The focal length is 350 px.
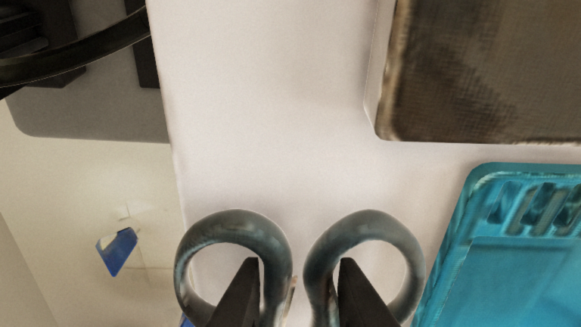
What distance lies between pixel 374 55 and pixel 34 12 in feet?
2.02

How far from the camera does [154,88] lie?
2.164ft

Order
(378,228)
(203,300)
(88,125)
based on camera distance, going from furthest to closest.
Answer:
(88,125) > (203,300) > (378,228)

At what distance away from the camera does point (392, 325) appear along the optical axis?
67mm

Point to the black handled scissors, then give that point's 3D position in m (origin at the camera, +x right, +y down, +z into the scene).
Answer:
(248, 229), at (-0.010, 0.015, 0.081)

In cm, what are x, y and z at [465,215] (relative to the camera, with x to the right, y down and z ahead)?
(4.5, 1.3, 9.1)

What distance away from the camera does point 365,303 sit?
7.3cm

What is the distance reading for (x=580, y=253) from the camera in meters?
0.10

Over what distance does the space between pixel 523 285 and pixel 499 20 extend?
9.1 centimetres

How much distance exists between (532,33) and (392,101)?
0.97 inches

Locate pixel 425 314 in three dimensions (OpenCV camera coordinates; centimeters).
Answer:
(4.3, 4.9, 11.4)

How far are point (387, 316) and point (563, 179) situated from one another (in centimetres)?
5.6

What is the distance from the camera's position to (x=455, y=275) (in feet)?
0.34

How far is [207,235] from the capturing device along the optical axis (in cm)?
8.1

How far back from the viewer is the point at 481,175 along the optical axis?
0.09 metres

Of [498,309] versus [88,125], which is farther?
[88,125]

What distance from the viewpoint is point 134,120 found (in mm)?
703

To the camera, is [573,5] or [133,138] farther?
[133,138]
